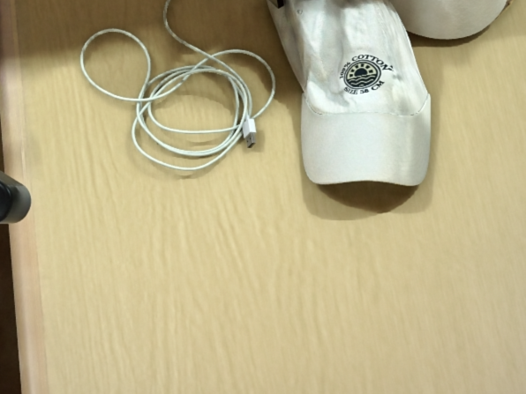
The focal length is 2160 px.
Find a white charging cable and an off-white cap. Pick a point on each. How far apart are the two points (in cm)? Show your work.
White charging cable: at (247, 132), depth ≈ 218.4 cm
Off-white cap: at (368, 94), depth ≈ 214.1 cm
Gap in the image plane ≈ 12.4 cm
Depth gap = 218.4 - 214.1 = 4.3 cm
Total distance = √(gap in the image plane² + depth gap²) = √(12.4² + 4.3²) = 13.1 cm
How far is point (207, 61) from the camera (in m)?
2.255
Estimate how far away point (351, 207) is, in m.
2.144
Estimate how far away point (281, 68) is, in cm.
224.7
